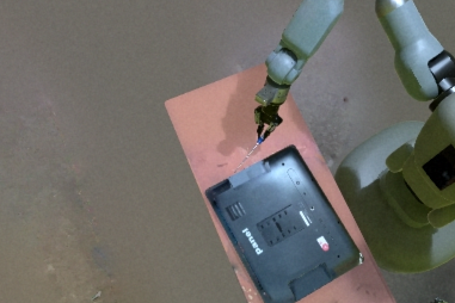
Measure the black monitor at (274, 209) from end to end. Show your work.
Actual span ~ 45.8 cm
Endpoints: (250, 166), (318, 288)
Span in pixels = sqrt((318 - 250)**2 + (288 - 166)**2) = 140 px
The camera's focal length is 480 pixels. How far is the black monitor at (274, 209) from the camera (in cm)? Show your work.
Distance from the camera = focal length * actual span / span in pixels = 480 * 45.8 / 140 = 157.0 cm
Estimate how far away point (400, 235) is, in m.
1.77
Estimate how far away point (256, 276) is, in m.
1.48
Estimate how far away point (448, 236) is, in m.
1.78
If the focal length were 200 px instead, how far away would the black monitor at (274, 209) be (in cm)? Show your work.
Distance from the camera = focal length * actual span / span in pixels = 200 * 45.8 / 140 = 65.4 cm
